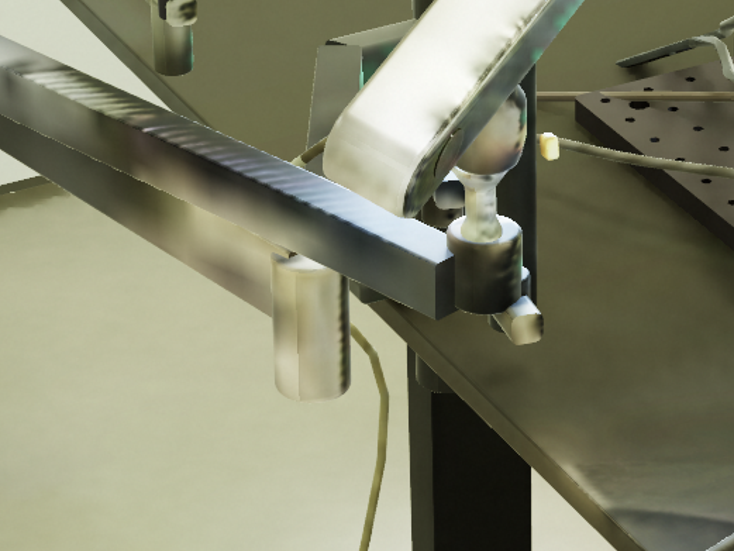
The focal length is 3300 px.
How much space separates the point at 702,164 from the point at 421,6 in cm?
20.3

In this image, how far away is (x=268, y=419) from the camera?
2.94 m

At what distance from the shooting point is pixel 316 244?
3.936 feet

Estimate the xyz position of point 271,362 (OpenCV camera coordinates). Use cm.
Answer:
(-8.8, 8.0, 302.8)

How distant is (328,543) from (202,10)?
0.98 meters

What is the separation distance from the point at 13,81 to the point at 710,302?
401 millimetres

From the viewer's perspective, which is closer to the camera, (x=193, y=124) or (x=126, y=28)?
(x=193, y=124)

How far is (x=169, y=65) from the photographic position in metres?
1.31

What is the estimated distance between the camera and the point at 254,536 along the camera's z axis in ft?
9.12

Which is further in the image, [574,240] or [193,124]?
[574,240]

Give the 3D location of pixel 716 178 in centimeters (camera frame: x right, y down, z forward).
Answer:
(17.2, -4.8, 162.8)

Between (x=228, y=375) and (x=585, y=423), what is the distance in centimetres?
156.5

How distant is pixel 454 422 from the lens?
2.29 metres

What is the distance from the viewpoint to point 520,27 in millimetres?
1085

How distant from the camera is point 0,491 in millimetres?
2849

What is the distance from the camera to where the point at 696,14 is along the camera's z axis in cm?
182.7

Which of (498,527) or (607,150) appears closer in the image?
(607,150)

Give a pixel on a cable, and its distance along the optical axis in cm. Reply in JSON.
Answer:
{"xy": [652, 161], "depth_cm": 160.2}
